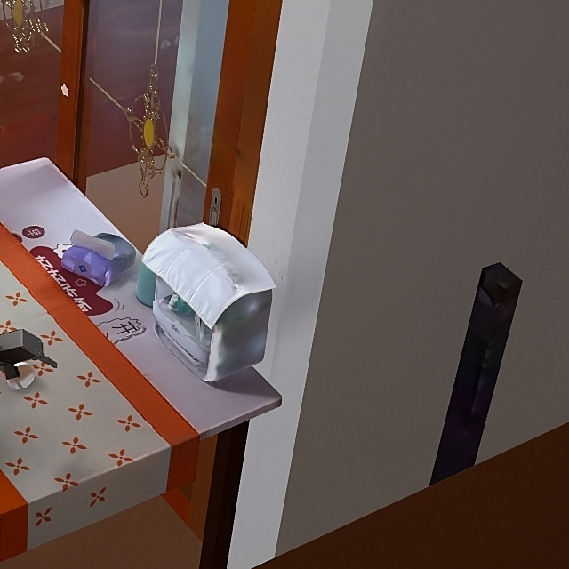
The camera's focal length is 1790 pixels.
the purple tissue pack at pixel (113,256) camera range: 467cm
point (22,384) depth from viewpoint: 436cm
camera depth of the white storage cabinet at pixel (229,294): 428cm
point (72,240) depth value: 470cm
distance camera to point (239,326): 436cm
